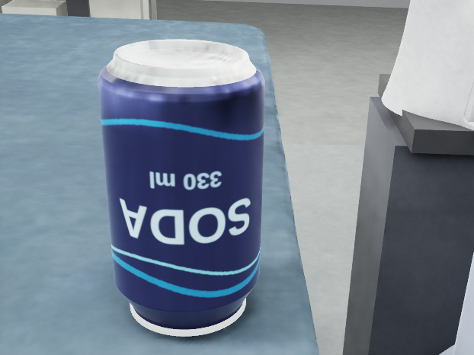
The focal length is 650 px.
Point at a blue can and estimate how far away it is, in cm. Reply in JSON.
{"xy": [213, 126], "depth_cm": 23.1}
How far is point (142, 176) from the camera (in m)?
0.24
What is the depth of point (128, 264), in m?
0.26
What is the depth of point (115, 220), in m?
0.26
